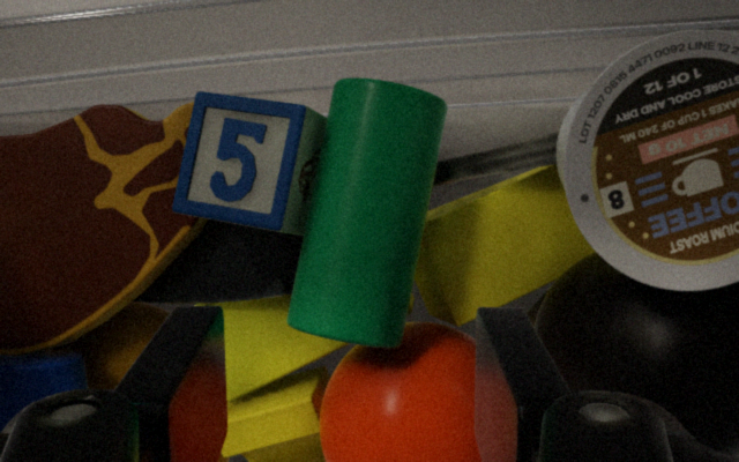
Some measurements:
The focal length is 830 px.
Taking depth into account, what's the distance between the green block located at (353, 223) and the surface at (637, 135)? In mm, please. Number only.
64
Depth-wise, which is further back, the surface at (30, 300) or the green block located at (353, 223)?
surface at (30, 300)
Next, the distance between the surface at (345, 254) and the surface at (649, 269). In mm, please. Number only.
65
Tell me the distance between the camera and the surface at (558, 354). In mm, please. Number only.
195
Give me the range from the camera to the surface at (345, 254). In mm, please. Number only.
187
